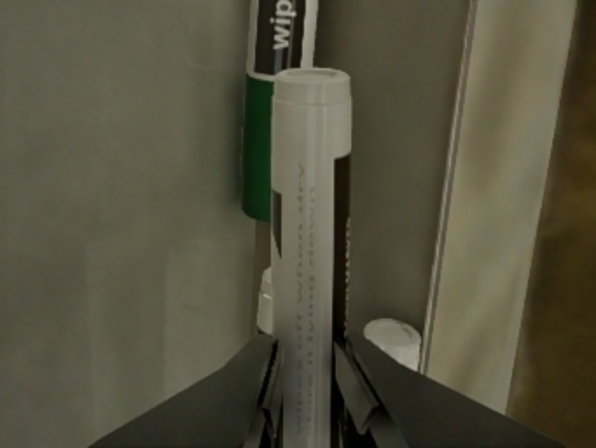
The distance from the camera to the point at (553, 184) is ninety-seven centimetres.
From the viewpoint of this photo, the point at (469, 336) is seventy centimetres away.
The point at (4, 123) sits thirteen centimetres from the camera.
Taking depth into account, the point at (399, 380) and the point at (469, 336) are sixty centimetres apart.
